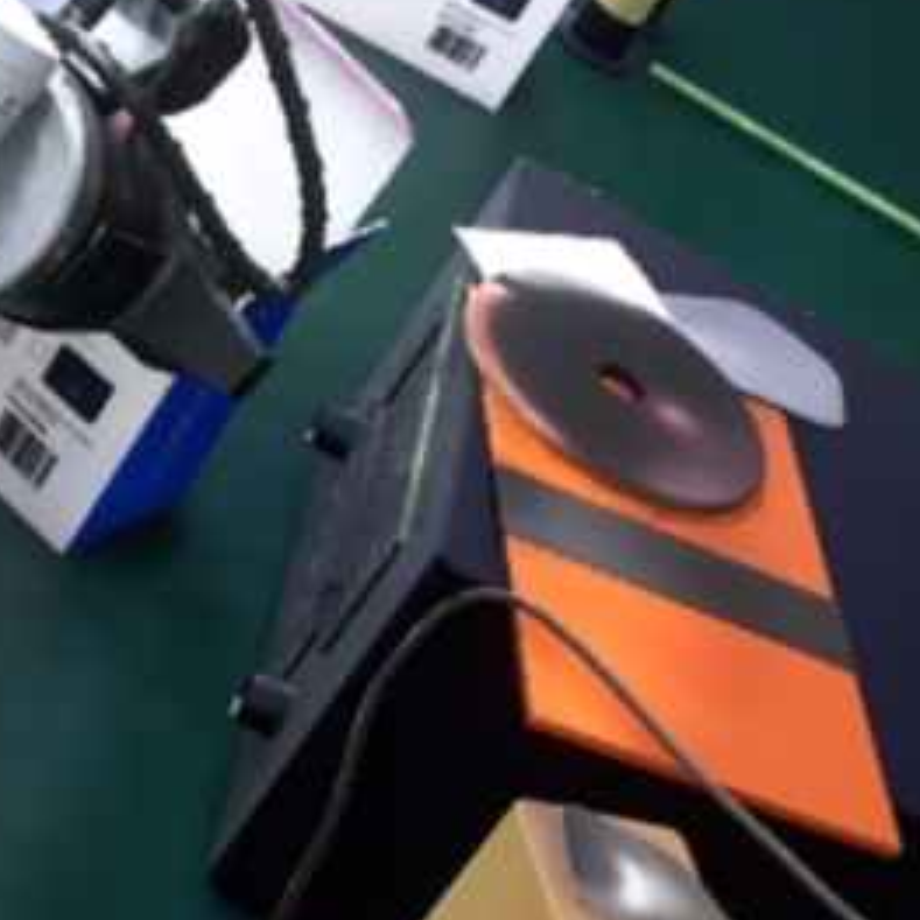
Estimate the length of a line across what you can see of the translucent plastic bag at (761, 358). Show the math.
True size: about 7.2 cm
Endpoints: (680, 293), (842, 423)
Size in the image = sqrt((842 - 680)^2 + (423 - 293)^2) = 208 px
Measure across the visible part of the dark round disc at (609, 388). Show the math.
True size: about 11.1 cm
Endpoints: (472, 297), (758, 487)
Size in the image = sqrt((758 - 472)^2 + (487 - 297)^2) = 343 px
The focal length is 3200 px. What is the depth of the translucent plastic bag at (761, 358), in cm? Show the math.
Depth = focal length * true size / size in the image = 3200 * 7.2 / 208 = 110.8 cm
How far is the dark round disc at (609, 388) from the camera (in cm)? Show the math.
Depth = focal length * true size / size in the image = 3200 * 11.1 / 343 = 103.6 cm
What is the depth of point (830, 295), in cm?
155.4
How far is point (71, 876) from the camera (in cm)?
98.9
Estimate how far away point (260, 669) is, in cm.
111.3
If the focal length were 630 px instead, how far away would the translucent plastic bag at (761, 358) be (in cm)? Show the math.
Depth = focal length * true size / size in the image = 630 * 7.2 / 208 = 21.8 cm
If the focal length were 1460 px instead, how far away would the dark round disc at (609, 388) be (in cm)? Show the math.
Depth = focal length * true size / size in the image = 1460 * 11.1 / 343 = 47.2 cm
